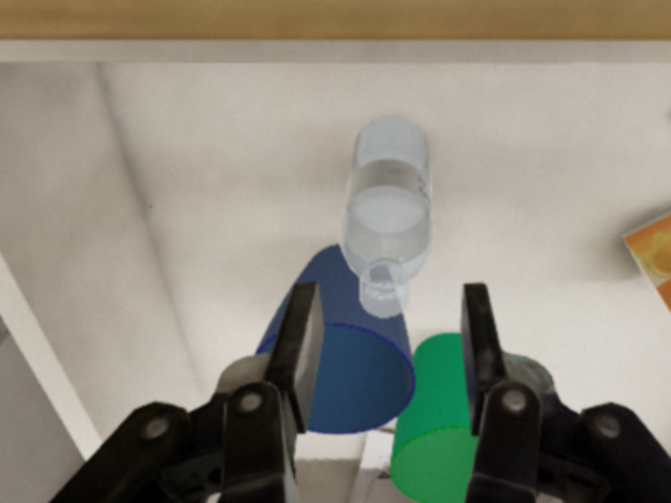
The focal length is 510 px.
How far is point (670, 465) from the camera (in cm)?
9.6
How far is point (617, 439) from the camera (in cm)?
10.1
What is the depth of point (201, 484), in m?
0.108
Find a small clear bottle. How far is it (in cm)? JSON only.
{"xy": [394, 145], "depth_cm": 21.9}
